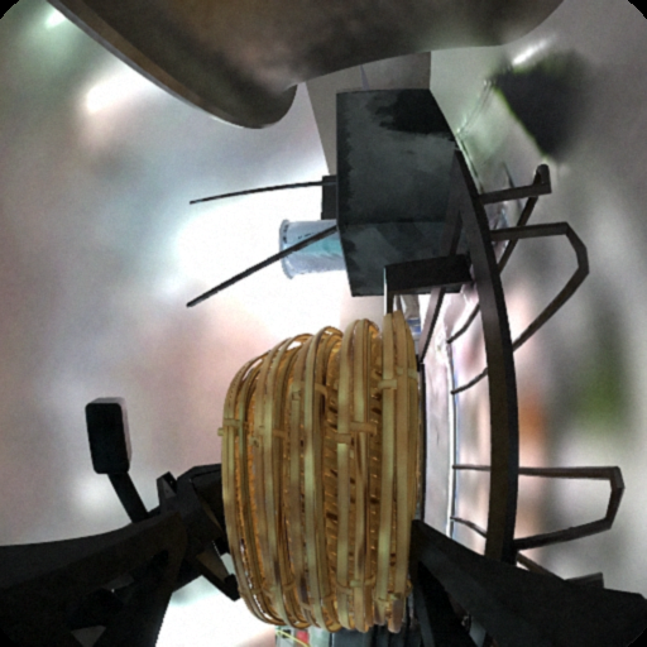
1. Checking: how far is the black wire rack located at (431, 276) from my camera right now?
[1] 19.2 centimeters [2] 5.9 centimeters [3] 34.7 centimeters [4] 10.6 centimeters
[4]
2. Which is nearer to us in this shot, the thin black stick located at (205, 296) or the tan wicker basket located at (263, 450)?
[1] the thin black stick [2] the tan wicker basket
[2]
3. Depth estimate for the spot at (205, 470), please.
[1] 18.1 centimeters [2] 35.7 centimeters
[1]
